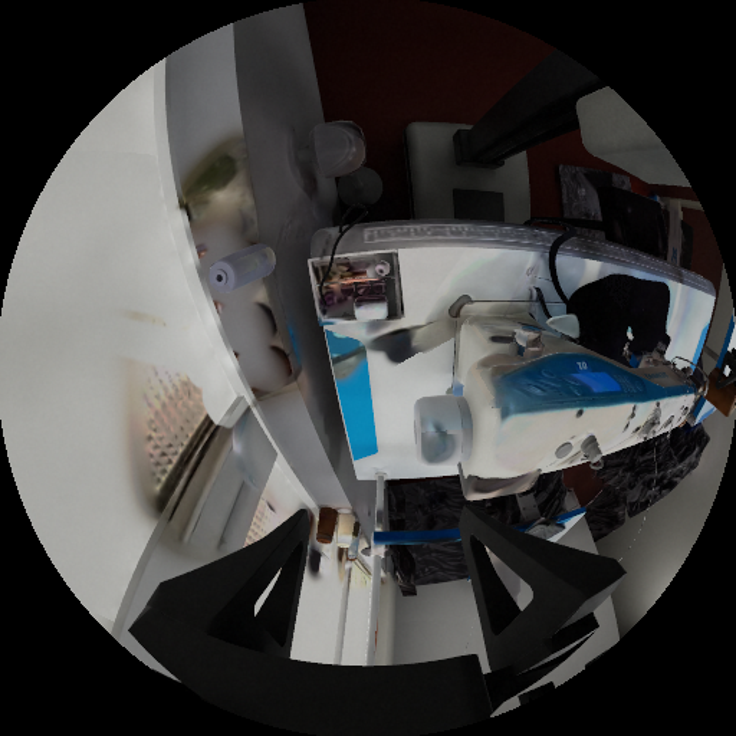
Is the black cord at [552, 247] in excess of 0.6m from the lens?
no
Which lies at a shorter distance from the camera: the lilac thread spool at [242, 272] or the spot at pixel [270, 253]?
lilac thread spool at [242, 272]
From where this photo was taken, how far away is the spot at pixel [522, 429]? In meters, please. Roughly is fine. Number only.
0.20
